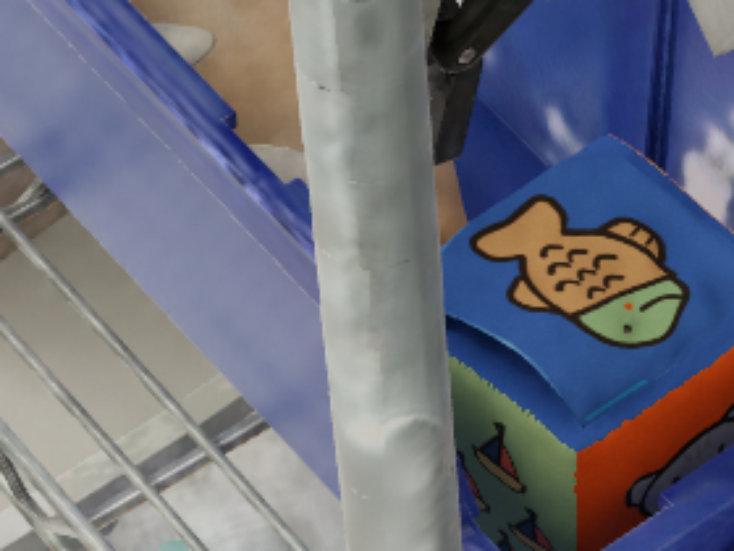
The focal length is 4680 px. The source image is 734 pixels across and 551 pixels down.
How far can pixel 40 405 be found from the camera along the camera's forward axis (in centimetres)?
211.8

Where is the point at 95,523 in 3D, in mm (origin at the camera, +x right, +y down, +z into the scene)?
(-69, 63, 1193)

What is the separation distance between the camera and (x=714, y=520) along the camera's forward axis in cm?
108.5

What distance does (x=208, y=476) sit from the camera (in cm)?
176.5

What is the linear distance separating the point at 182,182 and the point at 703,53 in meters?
0.13

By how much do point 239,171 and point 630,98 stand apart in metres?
0.15

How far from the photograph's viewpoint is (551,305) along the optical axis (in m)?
1.11

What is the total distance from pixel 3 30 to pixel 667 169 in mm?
173

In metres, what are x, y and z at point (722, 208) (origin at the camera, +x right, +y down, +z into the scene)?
(0.090, -0.017, 1.183)

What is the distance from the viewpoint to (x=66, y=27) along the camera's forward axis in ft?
3.71

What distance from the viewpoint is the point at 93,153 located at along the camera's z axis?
1.19m

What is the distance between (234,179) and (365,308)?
0.491 feet

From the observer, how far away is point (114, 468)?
1751 millimetres

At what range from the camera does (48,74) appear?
3.901 ft

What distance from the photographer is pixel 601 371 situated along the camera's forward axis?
1097 mm

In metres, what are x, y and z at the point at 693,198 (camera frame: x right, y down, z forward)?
(0.083, -0.020, 1.193)
